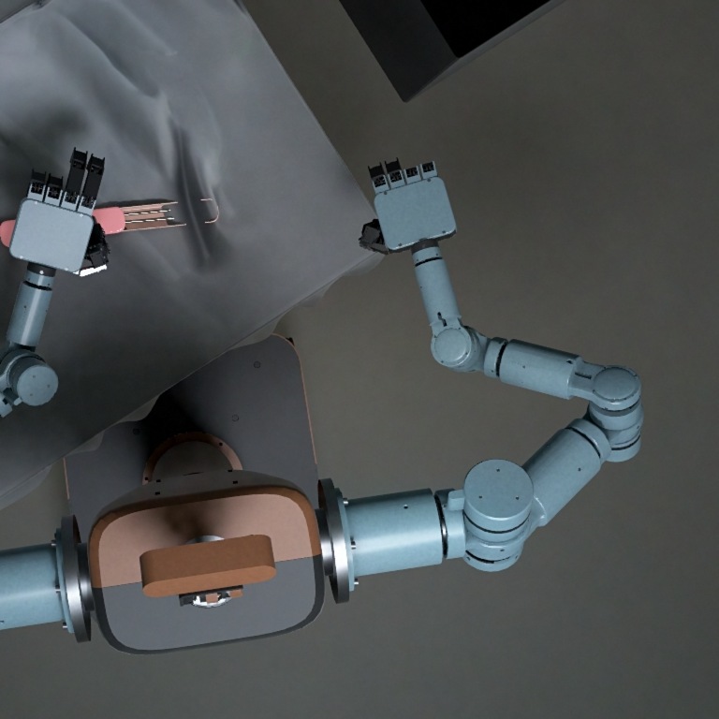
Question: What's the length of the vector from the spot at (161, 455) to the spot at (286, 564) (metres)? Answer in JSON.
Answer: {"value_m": 1.04}

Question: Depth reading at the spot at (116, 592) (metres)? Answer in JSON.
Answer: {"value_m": 2.03}

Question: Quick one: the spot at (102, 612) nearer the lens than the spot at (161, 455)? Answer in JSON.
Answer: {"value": true}

